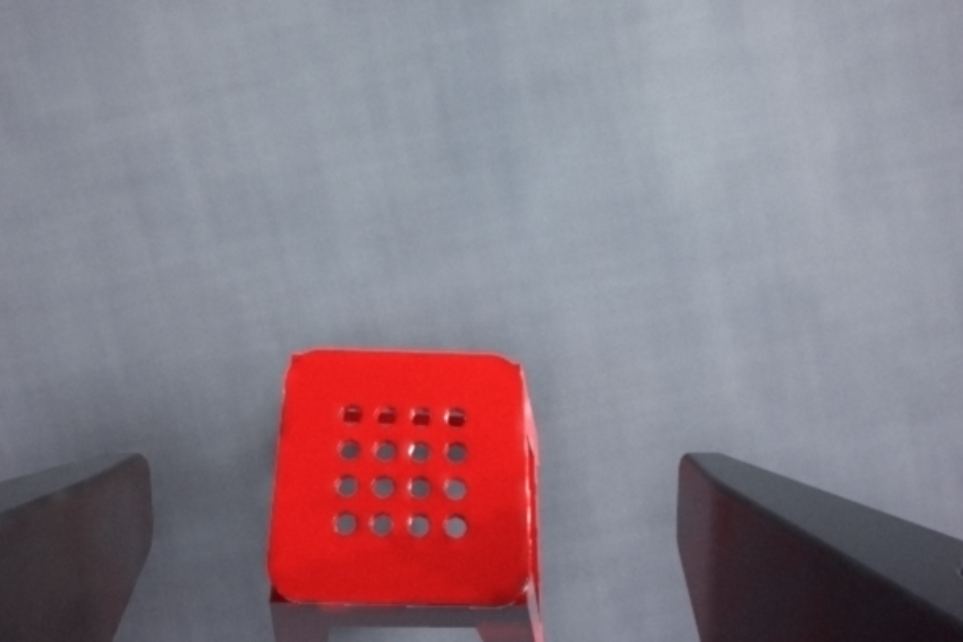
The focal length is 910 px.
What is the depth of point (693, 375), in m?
0.131
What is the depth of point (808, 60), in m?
0.125
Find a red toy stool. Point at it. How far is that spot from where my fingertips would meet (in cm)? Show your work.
Where the fingertips would meet: pixel (415, 504), depth: about 9.7 cm
Red toy stool: pixel (336, 593), depth: about 8.3 cm
Forward = object depth - fingertip depth = 8.3 - 9.7 = -1.4 cm
Right of the fingertips: about -0.6 cm
Down from the fingertips: about 0.5 cm
Total distance = sqrt(forward^2 + right^2 + down^2) = sqrt((-1.4)^2 + (-0.6)^2 + 0.5^2) = 1.6 cm
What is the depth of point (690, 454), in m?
0.092
